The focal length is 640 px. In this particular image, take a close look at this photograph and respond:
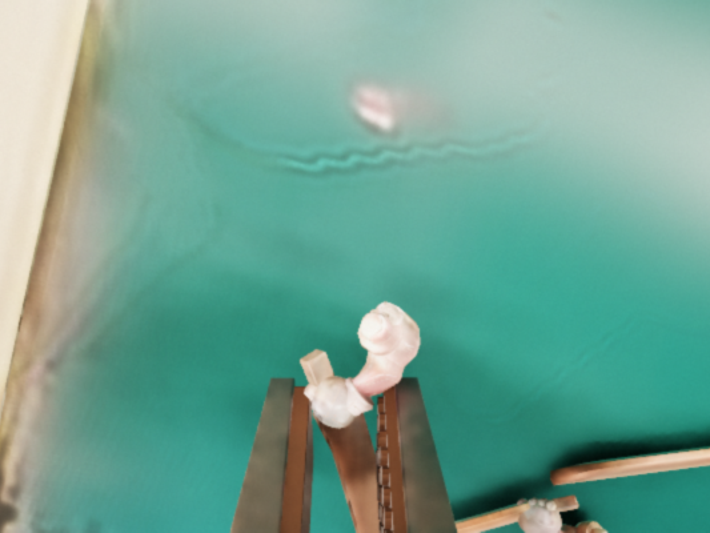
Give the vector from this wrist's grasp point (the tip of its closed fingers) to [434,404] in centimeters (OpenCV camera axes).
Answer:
(2.2, 0.3, 3.6)

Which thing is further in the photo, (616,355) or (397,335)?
(616,355)

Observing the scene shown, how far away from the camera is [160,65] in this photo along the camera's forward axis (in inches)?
5.11

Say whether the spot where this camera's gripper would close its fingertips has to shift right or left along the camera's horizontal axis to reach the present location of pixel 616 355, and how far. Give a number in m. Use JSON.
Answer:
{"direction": "right", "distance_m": 0.064}

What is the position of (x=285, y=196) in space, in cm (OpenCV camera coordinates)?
(-1.5, -1.5, 14.0)

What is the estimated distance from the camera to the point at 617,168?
0.455 feet

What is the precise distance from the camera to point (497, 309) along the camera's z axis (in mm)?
150

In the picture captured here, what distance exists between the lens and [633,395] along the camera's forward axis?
6.25 inches

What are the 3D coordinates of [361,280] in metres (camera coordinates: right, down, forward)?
(0.002, 0.003, 0.147)

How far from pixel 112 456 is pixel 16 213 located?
66 mm

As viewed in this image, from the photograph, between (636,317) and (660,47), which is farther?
(636,317)

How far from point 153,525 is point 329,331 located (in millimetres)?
75

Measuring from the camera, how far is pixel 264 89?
132 millimetres

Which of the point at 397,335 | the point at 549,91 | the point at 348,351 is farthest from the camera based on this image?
the point at 348,351

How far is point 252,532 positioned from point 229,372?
0.217 ft

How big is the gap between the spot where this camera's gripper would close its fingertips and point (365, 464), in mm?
9

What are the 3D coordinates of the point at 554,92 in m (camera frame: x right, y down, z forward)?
(0.041, -0.036, 0.133)

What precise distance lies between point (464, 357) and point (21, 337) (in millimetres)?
105

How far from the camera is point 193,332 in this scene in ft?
0.496

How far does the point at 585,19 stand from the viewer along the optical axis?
128 mm

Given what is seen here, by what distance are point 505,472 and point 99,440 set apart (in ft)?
0.340

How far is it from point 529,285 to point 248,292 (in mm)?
64

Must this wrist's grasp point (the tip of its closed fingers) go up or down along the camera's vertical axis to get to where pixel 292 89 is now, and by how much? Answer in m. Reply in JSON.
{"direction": "up", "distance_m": 0.067}

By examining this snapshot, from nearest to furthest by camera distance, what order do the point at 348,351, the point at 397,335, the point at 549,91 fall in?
the point at 397,335 < the point at 549,91 < the point at 348,351

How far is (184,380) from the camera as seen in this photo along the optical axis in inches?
6.13

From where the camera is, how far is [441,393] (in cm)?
15.8
